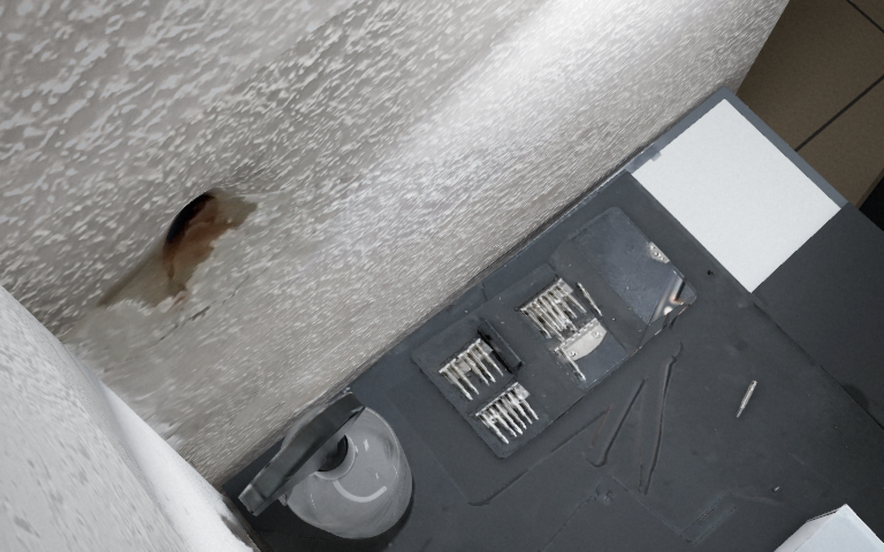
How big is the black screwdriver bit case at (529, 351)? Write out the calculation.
Physical size ≈ 20.3 cm
Opposite edges: (454, 407), (662, 253)
Size in pixels = √((662 - 454)² + (407 - 253)²) = 259 px
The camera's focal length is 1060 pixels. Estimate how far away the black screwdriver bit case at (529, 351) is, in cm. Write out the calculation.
Distance from the camera = focal length · physical size / size in pixels = 1060 · 20.3 / 259 = 83.1 cm
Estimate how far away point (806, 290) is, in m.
0.815
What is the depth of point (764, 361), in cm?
80.1
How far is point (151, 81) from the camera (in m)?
0.321
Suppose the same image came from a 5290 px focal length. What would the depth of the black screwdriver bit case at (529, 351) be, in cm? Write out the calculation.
Distance from the camera = focal length · physical size / size in pixels = 5290 · 20.3 / 259 = 414.6 cm
